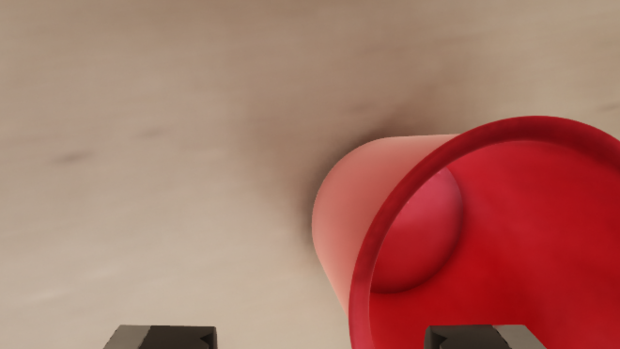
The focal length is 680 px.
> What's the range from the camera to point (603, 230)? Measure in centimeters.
approx. 16.5 cm
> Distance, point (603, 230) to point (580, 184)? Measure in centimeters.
approx. 1.3 cm
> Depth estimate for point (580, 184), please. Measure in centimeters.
approx. 16.3 cm
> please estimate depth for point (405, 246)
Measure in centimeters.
approx. 22.2 cm
